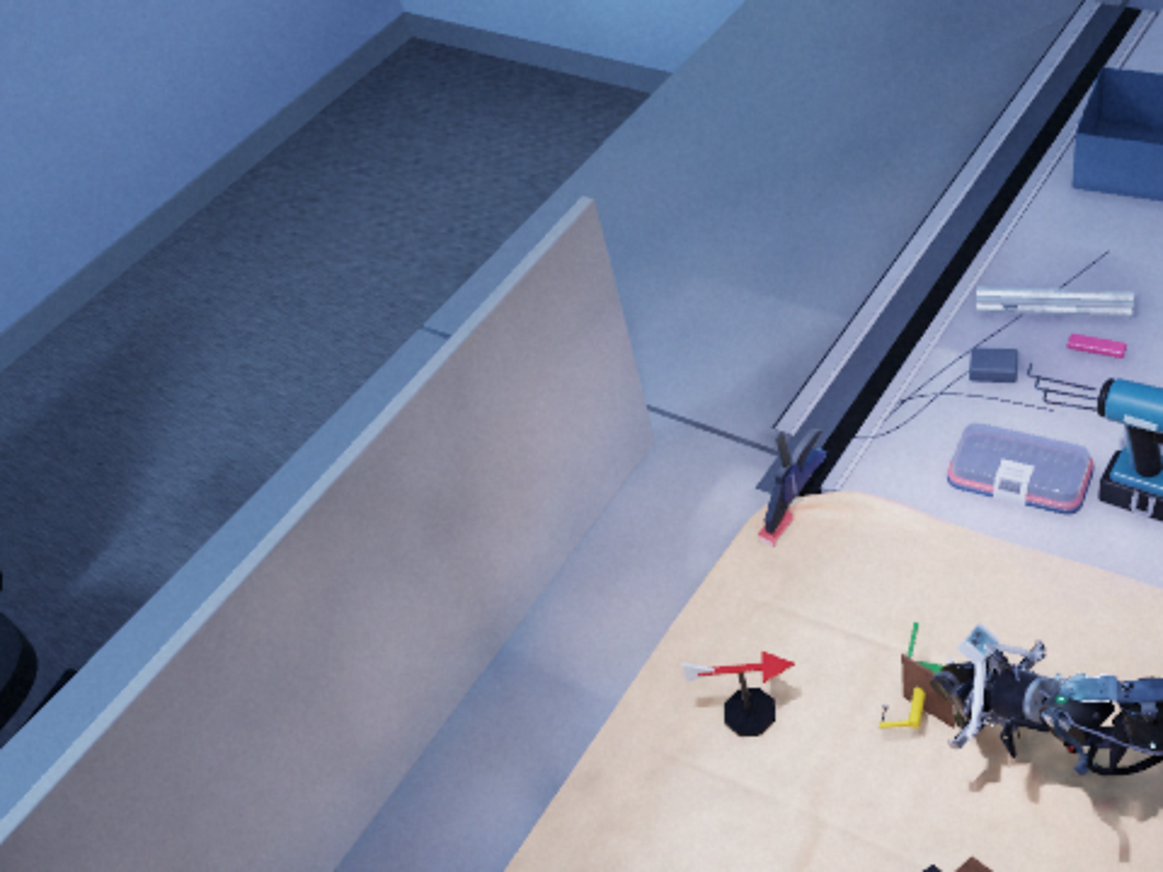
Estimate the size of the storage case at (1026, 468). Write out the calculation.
Physical size ~ 18.5 cm
Endpoints: (955, 453), (1089, 483)
Size in the image = sqrt((1089 - 955)**2 + (483 - 453)**2) = 137 px
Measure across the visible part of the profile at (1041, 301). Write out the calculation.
Physical size ~ 23.4 cm
Endpoints: (976, 300), (1133, 304)
Size in the image = sqrt((1133 - 976)**2 + (304 - 300)**2) = 157 px
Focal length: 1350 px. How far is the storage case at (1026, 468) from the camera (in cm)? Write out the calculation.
Distance from the camera = focal length * physical size / size in the image = 1350 * 18.5 / 137 = 182.3 cm
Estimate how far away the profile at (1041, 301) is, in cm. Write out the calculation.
Distance from the camera = focal length * physical size / size in the image = 1350 * 23.4 / 157 = 201.2 cm
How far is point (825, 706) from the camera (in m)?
1.663
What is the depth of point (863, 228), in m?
2.273
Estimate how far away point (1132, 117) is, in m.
2.365
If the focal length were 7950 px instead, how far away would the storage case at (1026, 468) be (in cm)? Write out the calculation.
Distance from the camera = focal length * physical size / size in the image = 7950 * 18.5 / 137 = 1073.5 cm
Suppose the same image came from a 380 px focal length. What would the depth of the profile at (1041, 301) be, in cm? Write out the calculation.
Distance from the camera = focal length * physical size / size in the image = 380 * 23.4 / 157 = 56.6 cm
